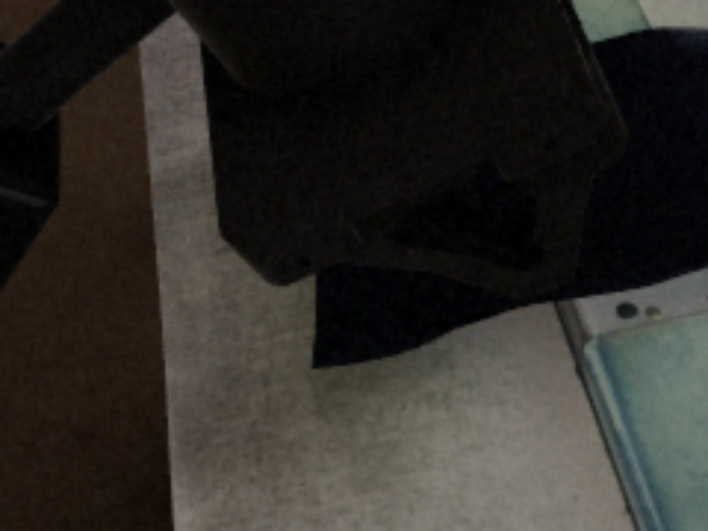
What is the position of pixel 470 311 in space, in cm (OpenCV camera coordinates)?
(3.0, 1.2, 28.1)

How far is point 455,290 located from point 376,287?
3.0cm

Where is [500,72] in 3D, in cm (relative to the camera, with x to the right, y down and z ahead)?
(2.3, -3.0, 17.6)

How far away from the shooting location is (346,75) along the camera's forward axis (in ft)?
0.620

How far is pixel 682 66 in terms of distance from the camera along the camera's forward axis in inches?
13.34

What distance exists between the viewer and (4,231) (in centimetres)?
21.5

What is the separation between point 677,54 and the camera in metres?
0.343

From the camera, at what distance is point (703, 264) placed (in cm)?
28.0

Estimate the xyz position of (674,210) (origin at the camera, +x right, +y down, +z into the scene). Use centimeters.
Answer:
(8.6, -1.5, 29.5)

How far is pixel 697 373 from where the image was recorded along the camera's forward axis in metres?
0.272

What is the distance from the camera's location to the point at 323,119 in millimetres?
190

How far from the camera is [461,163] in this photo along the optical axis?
176 millimetres

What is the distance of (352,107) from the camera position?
0.618ft

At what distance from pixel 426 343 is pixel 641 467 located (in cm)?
6.2
